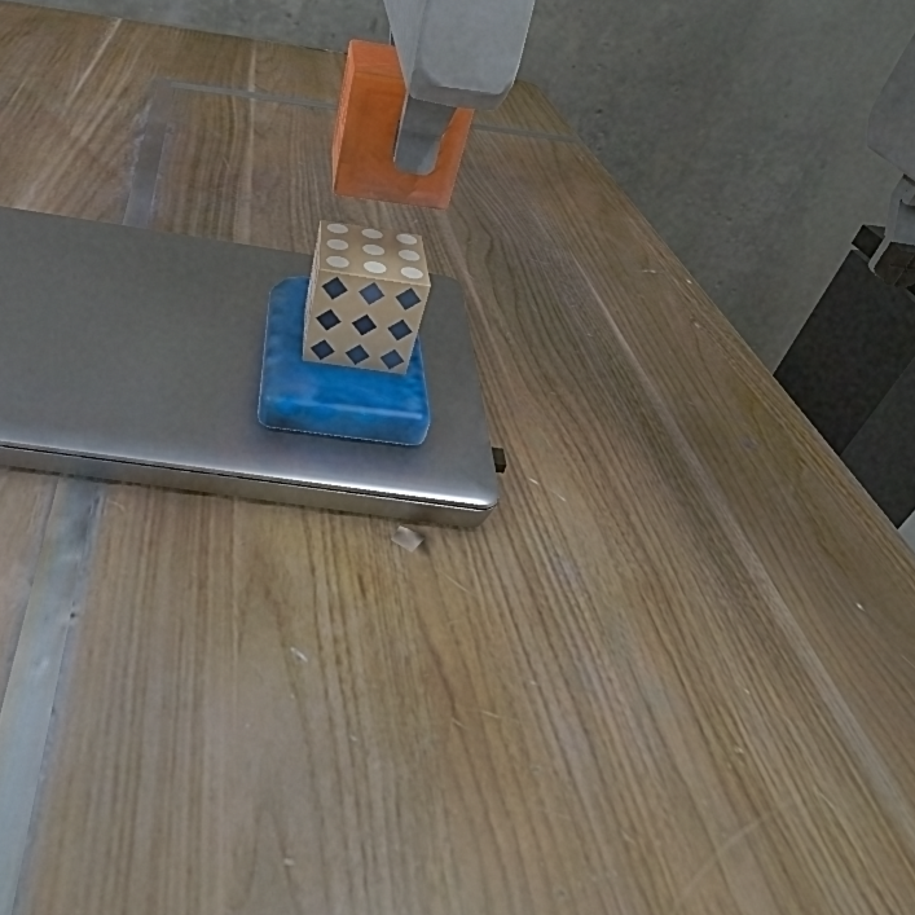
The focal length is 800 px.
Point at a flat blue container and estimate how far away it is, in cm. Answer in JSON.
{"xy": [394, 407], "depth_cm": 40.8}
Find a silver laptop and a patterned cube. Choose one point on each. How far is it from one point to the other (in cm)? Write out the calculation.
Silver laptop: pixel (167, 350), depth ≈ 45.1 cm
Patterned cube: pixel (390, 286), depth ≈ 39.7 cm
Difference in the image plane ≈ 12.6 cm
Depth difference = 45.1 − 39.7 = 5.4 cm
Total distance = √(difference in the image plane² + depth difference²) = √(12.6² + 5.4²) = 13.7 cm
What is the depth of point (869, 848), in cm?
31.5
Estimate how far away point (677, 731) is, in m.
0.34
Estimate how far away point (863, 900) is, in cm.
29.9
